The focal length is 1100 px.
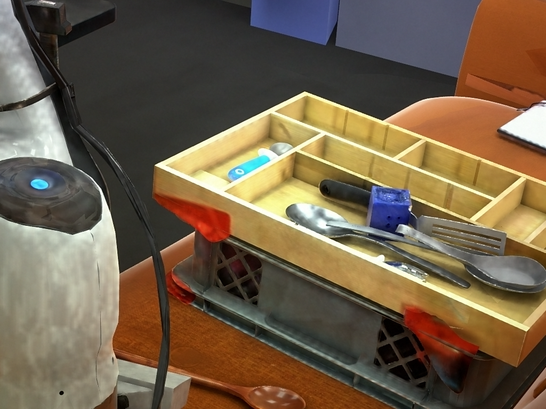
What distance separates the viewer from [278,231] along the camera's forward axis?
1.138 metres

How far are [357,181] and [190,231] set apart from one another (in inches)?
44.93

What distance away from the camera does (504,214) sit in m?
1.261

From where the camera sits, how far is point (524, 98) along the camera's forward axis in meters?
1.966

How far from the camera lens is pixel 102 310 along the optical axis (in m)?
0.620

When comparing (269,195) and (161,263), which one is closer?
(161,263)

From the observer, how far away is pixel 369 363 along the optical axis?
3.762 feet

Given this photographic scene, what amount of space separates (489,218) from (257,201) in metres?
0.259

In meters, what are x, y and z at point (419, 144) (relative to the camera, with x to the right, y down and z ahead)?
(0.177, -0.073, 1.333)

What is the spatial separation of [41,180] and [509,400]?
2.298ft

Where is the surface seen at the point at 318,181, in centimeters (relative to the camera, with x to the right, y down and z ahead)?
(5.2, -2.7, 127.5)

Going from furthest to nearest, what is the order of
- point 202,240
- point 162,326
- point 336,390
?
point 202,240, point 336,390, point 162,326

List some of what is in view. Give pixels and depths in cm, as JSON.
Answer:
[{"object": "silver utensil", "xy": [336, 223], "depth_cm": 118.3}, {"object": "silver spoon", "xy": [521, 273], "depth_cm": 112.9}]

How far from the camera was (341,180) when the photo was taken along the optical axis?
1.255m

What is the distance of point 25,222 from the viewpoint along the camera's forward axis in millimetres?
582

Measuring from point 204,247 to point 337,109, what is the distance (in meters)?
0.290

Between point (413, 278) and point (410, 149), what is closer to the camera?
point (413, 278)

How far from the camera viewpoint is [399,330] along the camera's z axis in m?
1.129
